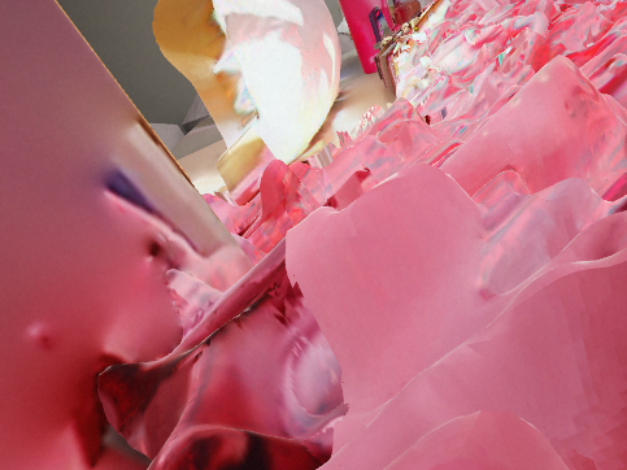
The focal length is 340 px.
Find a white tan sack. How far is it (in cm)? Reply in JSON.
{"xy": [273, 17], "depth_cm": 58.5}
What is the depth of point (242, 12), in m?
0.56
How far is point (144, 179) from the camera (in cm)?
17.0
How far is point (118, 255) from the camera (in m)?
0.15
